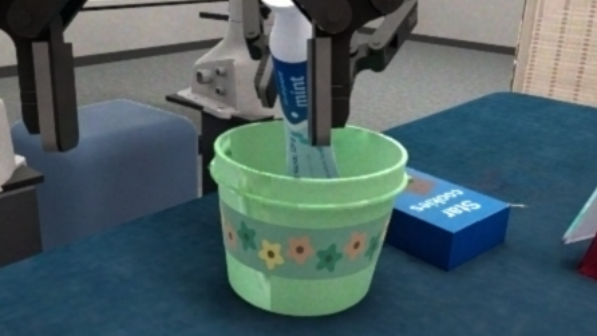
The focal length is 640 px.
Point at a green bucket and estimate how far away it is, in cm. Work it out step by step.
Location: (303, 228)
Edge pixels: (220, 213), (387, 224)
Apparent size = √((387 − 220)² + (224 − 213)²) = 167 px
Real size ≈ 12.4 cm
Distance from the camera = focal length × real size ÷ apparent size = 640 × 12.4 ÷ 167 = 47.5 cm
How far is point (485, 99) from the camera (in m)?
1.16
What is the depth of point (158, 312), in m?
0.47
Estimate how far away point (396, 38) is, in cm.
44.9
